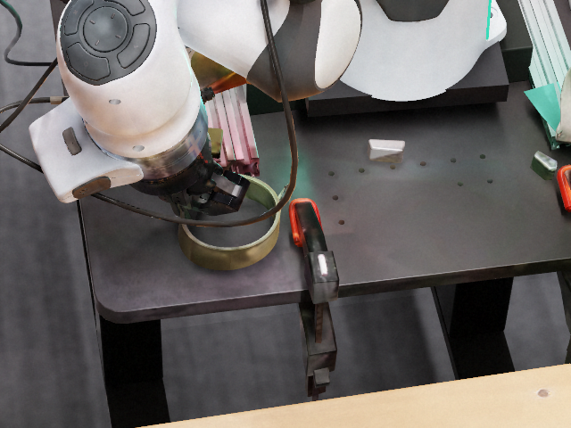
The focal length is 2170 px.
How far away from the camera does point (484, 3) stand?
1800mm

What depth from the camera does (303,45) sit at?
1.485 metres

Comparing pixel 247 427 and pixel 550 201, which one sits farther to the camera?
pixel 550 201

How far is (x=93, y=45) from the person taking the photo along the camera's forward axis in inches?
57.69

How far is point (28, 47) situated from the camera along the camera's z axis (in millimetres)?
3041

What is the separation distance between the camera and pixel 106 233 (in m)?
1.794

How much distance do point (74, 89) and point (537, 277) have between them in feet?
4.655

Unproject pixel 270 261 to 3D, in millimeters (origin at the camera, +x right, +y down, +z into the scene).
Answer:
(-12, 39, 1779)

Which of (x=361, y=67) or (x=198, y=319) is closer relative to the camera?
(x=361, y=67)

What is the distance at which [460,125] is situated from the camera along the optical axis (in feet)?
6.142

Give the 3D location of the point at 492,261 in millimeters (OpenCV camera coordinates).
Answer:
(170, 39, 1784)

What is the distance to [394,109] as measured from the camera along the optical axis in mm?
1829

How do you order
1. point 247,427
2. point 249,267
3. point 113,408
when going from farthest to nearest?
point 113,408 → point 249,267 → point 247,427

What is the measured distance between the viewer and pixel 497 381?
1691 millimetres

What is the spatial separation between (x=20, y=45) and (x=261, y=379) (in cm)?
65.3

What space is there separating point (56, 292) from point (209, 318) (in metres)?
0.200

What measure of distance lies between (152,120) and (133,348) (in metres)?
1.034
